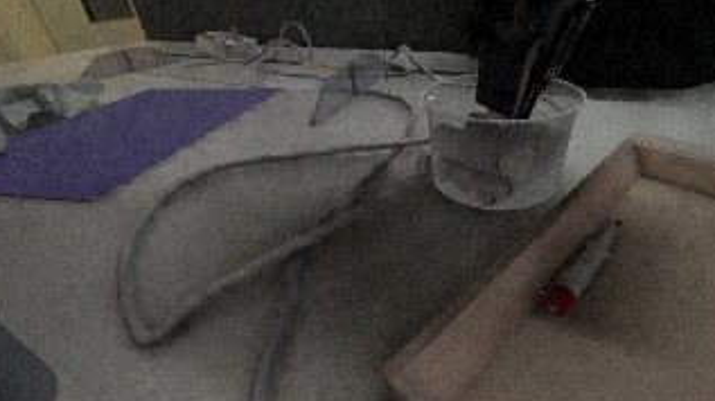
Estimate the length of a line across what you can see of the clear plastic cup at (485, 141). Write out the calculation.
Real size ≈ 9.5 cm
Endpoints: (429, 139), (568, 146)
Apparent size = √((568 - 429)² + (146 - 139)²) = 139 px
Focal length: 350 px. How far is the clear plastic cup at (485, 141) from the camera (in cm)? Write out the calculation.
Depth = focal length × real size / apparent size = 350 × 9.5 / 139 = 23.9 cm
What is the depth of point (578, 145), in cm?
34.2
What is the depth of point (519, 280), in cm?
17.8
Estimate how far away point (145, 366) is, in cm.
16.8
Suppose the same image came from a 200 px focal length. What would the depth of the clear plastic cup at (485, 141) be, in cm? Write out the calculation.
Depth = focal length × real size / apparent size = 200 × 9.5 / 139 = 13.7 cm
